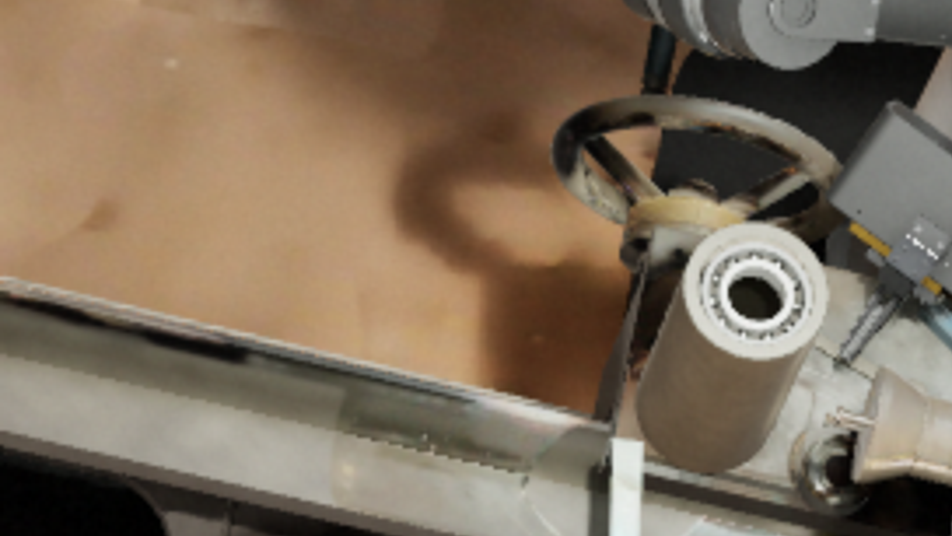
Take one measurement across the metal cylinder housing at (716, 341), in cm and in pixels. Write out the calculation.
Real size ≈ 8.9 cm
Endpoints: (665, 317), (794, 378)
Apparent size = sqrt((794 - 665)^2 + (378 - 317)^2) = 143 px
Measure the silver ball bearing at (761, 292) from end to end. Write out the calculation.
Real size ≈ 7.1 cm
Endpoints: (700, 292), (811, 292)
Apparent size = 811 - 700 = 111 px
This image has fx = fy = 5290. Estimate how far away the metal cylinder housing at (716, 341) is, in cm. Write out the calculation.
Depth = focal length * real size / apparent size = 5290 * 8.9 / 143 = 329.2 cm
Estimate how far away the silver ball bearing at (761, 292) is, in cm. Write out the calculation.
Depth = focal length * real size / apparent size = 5290 * 7.1 / 111 = 338.4 cm
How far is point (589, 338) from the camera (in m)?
4.234
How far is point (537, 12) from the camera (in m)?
4.331
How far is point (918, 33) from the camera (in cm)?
323.9
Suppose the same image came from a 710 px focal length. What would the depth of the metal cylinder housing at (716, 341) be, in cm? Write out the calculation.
Depth = focal length * real size / apparent size = 710 * 8.9 / 143 = 44.2 cm
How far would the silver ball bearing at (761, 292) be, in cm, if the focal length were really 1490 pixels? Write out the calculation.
Depth = focal length * real size / apparent size = 1490 * 7.1 / 111 = 95.3 cm
